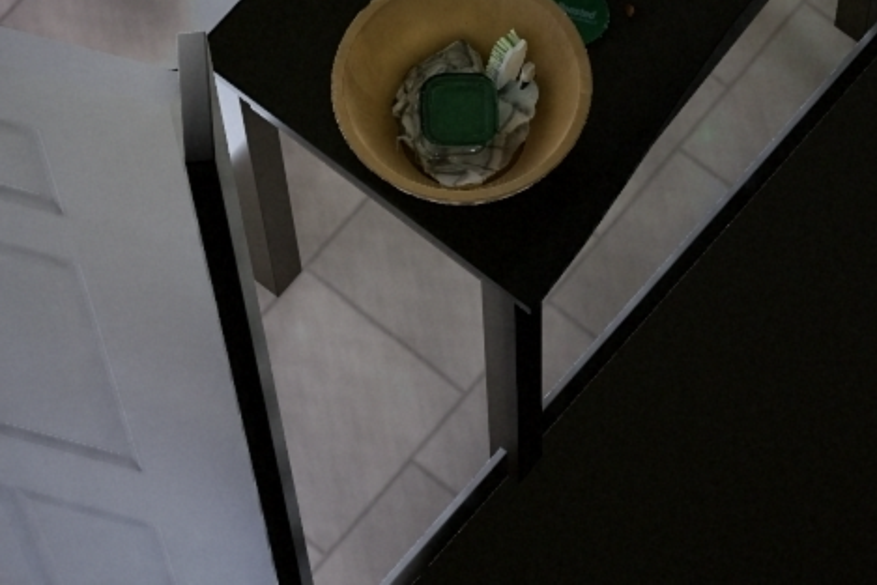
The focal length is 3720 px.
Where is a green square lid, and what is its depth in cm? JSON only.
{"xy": [445, 111], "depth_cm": 451.4}
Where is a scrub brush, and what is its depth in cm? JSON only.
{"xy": [503, 57], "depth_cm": 452.4}
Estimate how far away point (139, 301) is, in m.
3.654
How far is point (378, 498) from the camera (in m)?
5.181
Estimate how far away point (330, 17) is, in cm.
465.9
